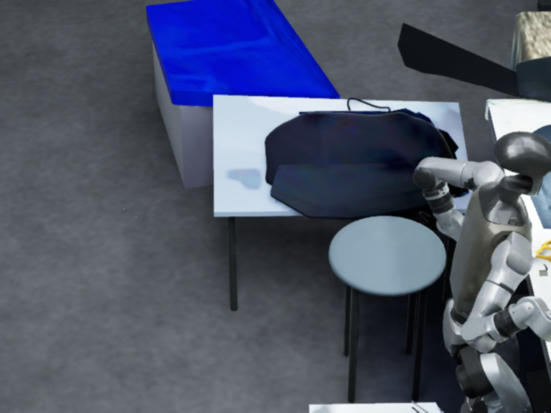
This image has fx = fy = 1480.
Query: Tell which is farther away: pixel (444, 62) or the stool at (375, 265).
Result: pixel (444, 62)
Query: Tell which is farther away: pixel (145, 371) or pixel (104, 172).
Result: pixel (104, 172)
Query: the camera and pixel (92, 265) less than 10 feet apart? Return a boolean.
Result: false
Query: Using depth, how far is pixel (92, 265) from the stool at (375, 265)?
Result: approx. 3.8 feet
